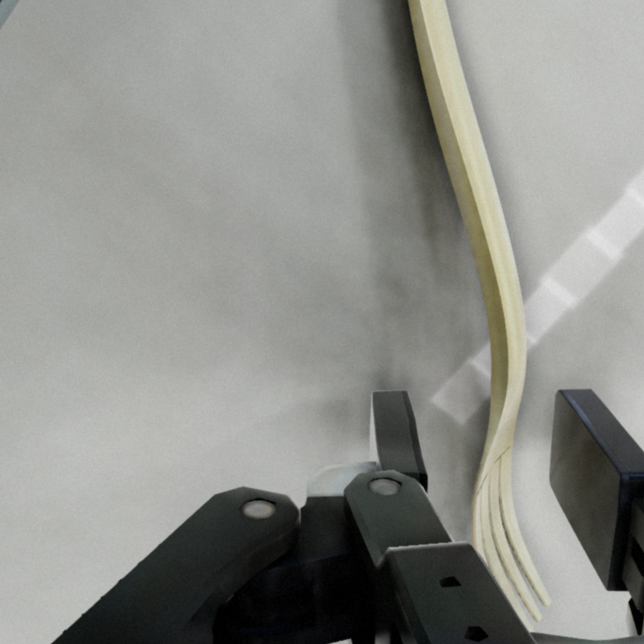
### What depth does the camera see the cream fork @ [433, 53] at (m)?
0.147 m

### How long would a straight line from the point at [615, 509] to the cream fork @ [433, 53] be (m)?
0.081 m

### Compared to the point at [615, 509], how much farther from the lens is the point at [581, 404] (m)?
0.023 m

### What distance is there between the point at [391, 426] and the point at [589, 460] (m)?
0.034 m

### Please report the distance between the lens and the point at [589, 460]. Report lengths in m.
0.147 m

### So how much further back is the point at [239, 639] than the point at [134, 609], then (m)?
0.022 m

### What is the depth value of the point at [391, 426] (m)?
0.151 m

### Could you tell me how far apart the point at [581, 404] and the point at [239, 639] really are (m)?
0.077 m

